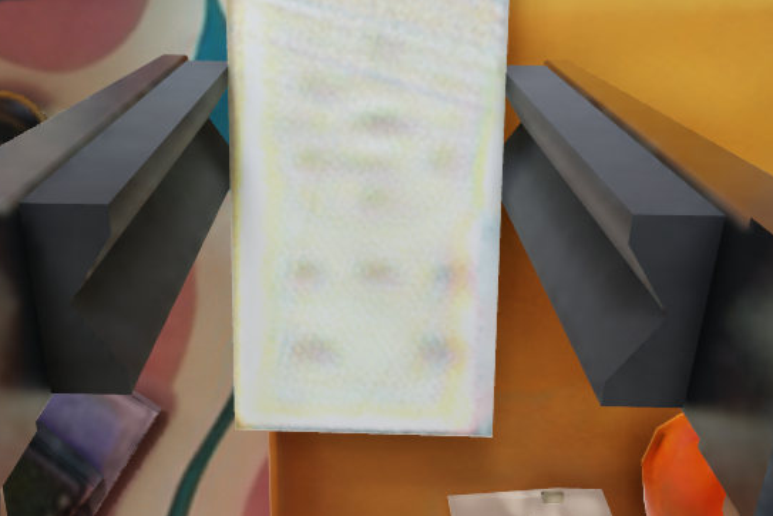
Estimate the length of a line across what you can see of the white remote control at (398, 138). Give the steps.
Real span ≈ 4.3 cm
Edges: (229, 138), (503, 138)
Span in pixels = 503 - 229 = 274 px
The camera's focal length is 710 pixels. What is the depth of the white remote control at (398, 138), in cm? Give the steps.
Distance from the camera = focal length * real span / span in pixels = 710 * 4.3 / 274 = 11.1 cm
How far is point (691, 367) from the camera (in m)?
0.06
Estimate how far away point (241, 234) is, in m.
0.11
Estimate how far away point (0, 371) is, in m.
0.06
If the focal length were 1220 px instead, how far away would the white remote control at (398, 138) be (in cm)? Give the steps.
Distance from the camera = focal length * real span / span in pixels = 1220 * 4.3 / 274 = 19.1 cm
